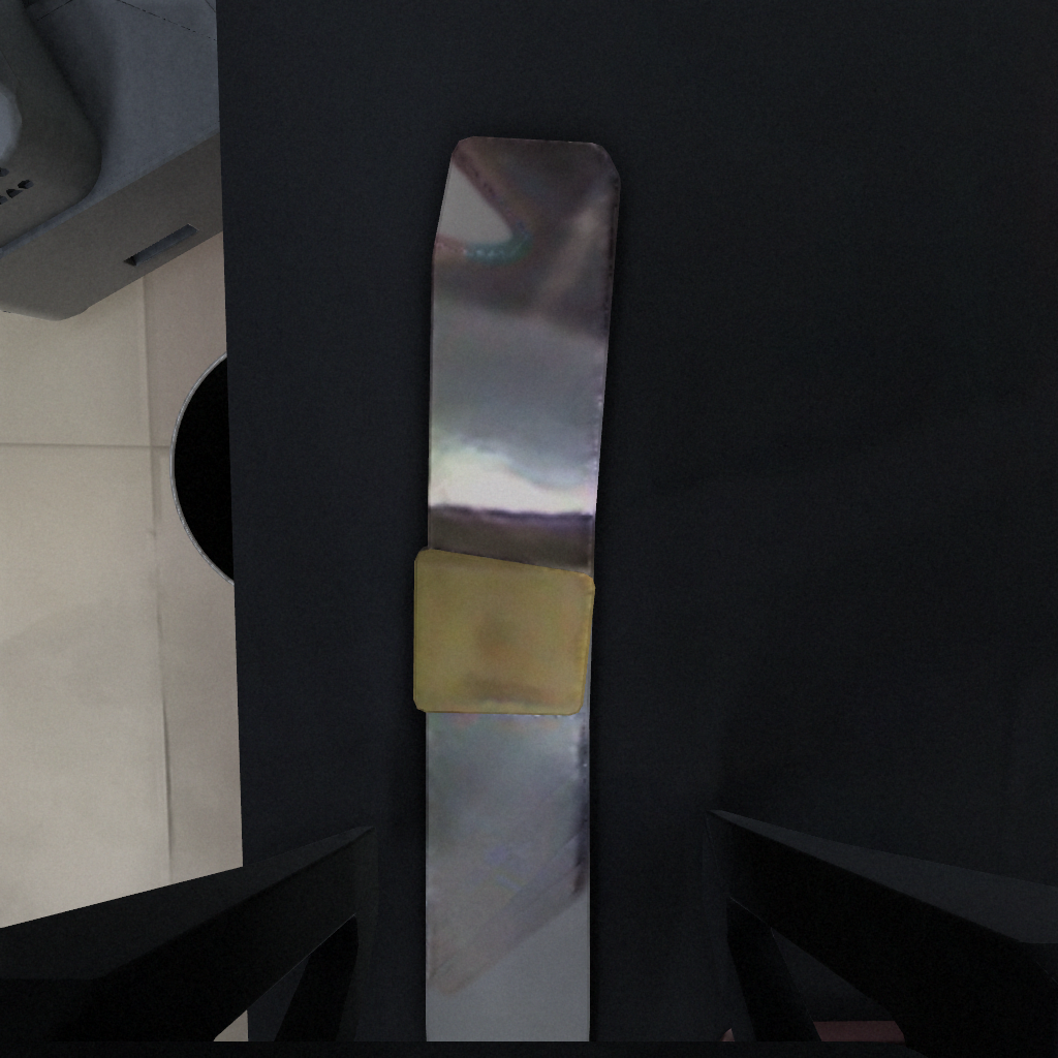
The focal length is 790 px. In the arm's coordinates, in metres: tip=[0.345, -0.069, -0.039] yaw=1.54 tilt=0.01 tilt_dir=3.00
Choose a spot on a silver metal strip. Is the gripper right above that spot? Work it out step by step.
Silver metal strip: at (543, 196)
Where the gripper would land: (538, 846)
Offset right in the image ≈ 0.001 m
Offset up in the image ≈ 0.099 m
Image right, in the arm's axes = (cos(yaw), sin(yaw)) = (cos(1.54), sin(1.54)) = (0.031, 1.000)
Image up, in the arm's axes = (-sin(yaw), cos(yaw)) = (-1.000, 0.031)
Move = offset right * image right + offset up * image up = 0.001 * (0.031, 1.000) + 0.099 * (-1.000, 0.031) = (-0.099, 0.004) m
New position = tip + move = (0.345, -0.069) + (-0.099, 0.004) = (0.246, -0.065) m
Distance to move = sqrt((-0.099)^2 + 0.004^2) = 0.099 m
Lined up (within 0.02 m)? 0.099 >= 0.02, so no
